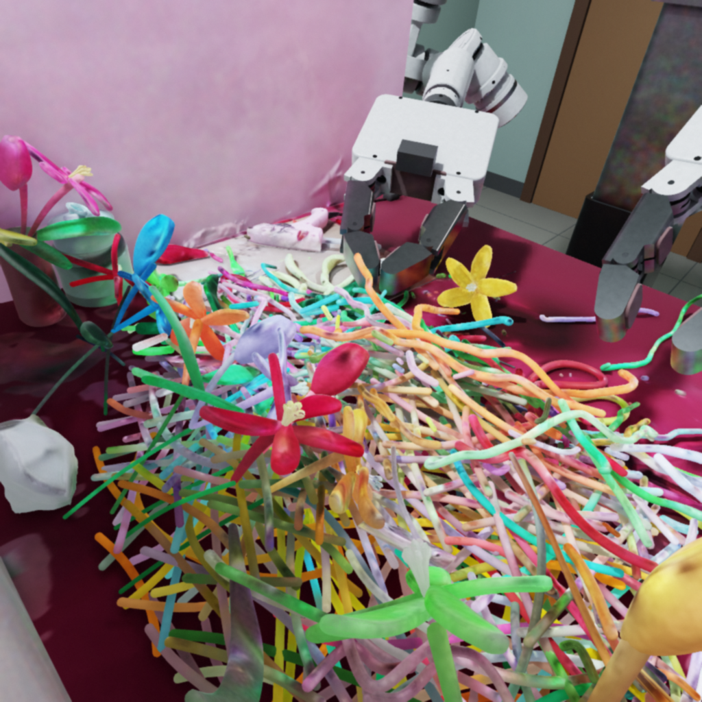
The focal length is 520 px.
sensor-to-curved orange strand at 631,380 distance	0.41 metres
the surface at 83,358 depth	0.48 metres
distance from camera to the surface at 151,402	0.44 metres
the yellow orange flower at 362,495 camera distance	0.30 metres
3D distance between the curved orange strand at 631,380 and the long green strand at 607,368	0.18 metres
